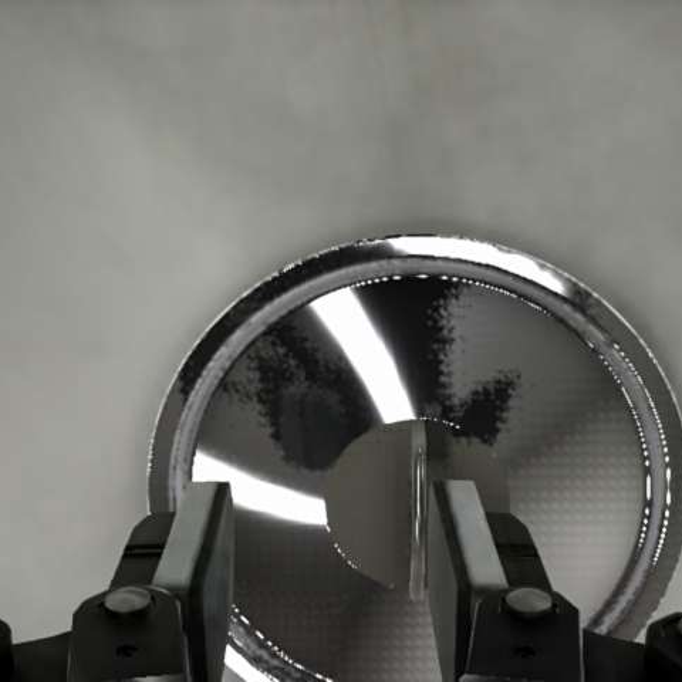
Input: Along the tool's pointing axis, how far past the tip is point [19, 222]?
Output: That'd be 34 mm.
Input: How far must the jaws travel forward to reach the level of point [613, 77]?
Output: Approximately 30 mm.
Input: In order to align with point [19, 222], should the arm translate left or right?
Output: Left, I think.
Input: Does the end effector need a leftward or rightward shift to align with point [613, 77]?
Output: From what I can see, right.
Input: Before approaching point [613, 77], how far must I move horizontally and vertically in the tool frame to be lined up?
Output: Move the gripper 47 mm right and 69 mm up.
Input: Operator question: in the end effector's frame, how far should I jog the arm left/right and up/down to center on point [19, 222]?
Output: The alignment correction needed for point [19, 222] in gripper coordinates is 55 mm left and 44 mm up.
